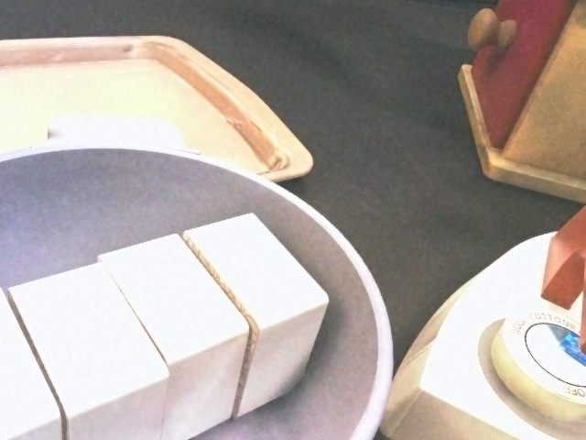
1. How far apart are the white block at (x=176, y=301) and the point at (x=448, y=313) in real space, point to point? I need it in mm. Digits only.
95
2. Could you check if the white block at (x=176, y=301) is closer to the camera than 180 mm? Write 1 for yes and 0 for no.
1
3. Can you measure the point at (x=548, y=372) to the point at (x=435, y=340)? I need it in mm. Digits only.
32
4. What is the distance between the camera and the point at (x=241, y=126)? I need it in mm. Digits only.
296
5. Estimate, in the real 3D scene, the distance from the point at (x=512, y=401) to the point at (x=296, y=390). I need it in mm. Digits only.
61
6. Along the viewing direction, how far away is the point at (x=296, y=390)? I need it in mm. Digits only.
164
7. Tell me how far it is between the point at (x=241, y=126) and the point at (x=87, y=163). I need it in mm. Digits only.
134
